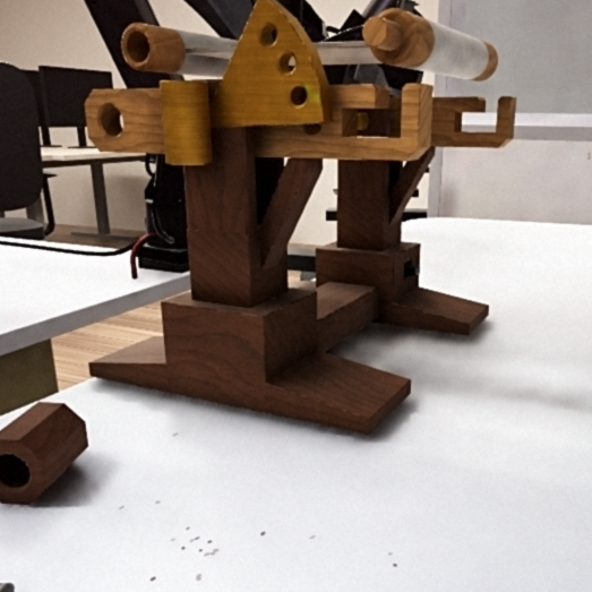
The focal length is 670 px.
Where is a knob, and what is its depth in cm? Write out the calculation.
Position in the image: (6, 477)
Edges: (5, 426), (56, 477)
Size in the image = √((56 − 5)² + (477 − 426)²) = 72 px
Actual size ≈ 2.0 cm
Distance = focal length × actual size / size in the image = 670 × 2.0 / 72 = 18.6 cm
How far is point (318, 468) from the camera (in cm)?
20.7
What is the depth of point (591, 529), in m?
0.177
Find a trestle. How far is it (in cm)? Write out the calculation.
Position in the image: (263, 346)
Edges: (284, 8), (289, 417)
Size in the image = √((289 − 284)² + (417 − 8)²) = 409 px
Actual size ≈ 12.9 cm
Distance = focal length × actual size / size in the image = 670 × 12.9 / 409 = 21.1 cm
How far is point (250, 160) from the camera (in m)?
0.223
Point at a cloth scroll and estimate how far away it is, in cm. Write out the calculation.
Position in the image: (387, 33)
Edges: (404, 67), (410, 12)
Size in the image = √((410 − 404)² + (67 − 12)²) = 55 px
Actual size ≈ 1.6 cm
Distance = focal length × actual size / size in the image = 670 × 1.6 / 55 = 19.5 cm
